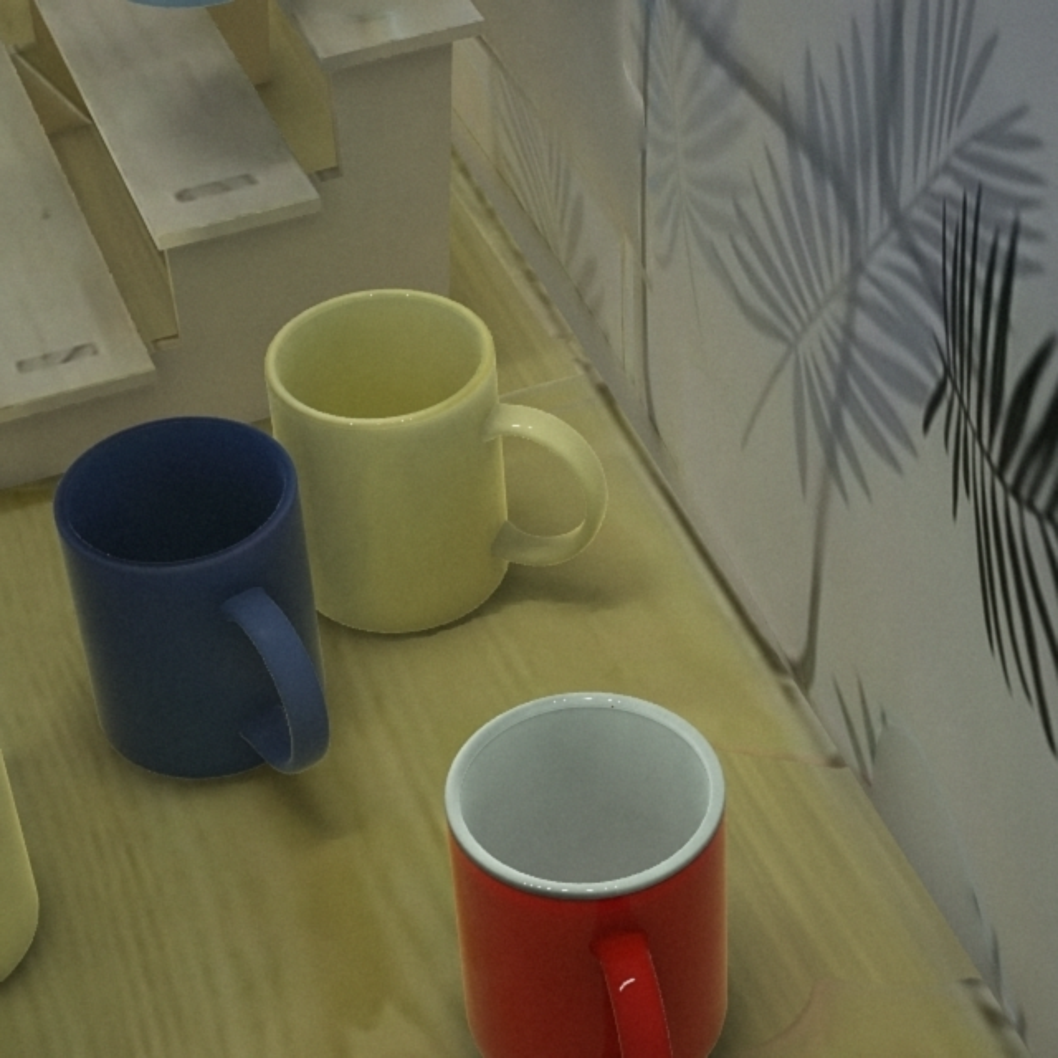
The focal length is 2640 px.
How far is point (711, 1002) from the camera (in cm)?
77.9
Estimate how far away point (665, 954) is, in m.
0.744
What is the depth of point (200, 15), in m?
1.080
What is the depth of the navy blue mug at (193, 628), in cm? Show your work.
Real span ≈ 12.2 cm
Endpoints: (164, 418), (215, 778)
Apparent span = √((215 - 164)² + (778 - 418)²) = 364 px
Distance = focal length × real span / apparent span = 2640 × 12.2 / 364 = 88.5 cm
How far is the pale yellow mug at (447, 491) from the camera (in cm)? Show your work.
Real span ≈ 11.7 cm
Endpoints: (398, 289), (476, 606)
Apparent span = √((476 - 398)² + (606 - 289)²) = 326 px
Distance = focal length × real span / apparent span = 2640 × 11.7 / 326 = 94.7 cm
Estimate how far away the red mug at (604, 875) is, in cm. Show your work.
Real span ≈ 7.8 cm
Endpoints: (451, 875), (725, 875)
Apparent span = 725 - 451 = 274 px
Distance = focal length × real span / apparent span = 2640 × 7.8 / 274 = 75.2 cm
